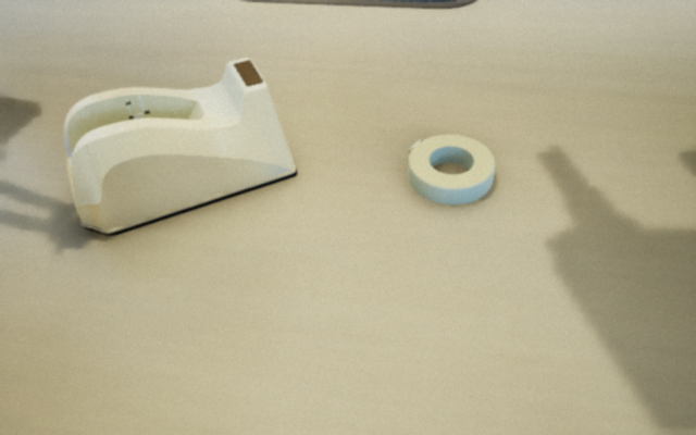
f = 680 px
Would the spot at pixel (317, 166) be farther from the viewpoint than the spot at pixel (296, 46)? no
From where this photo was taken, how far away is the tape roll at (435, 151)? ~0.377 meters
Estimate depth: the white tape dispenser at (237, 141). ~0.355 meters
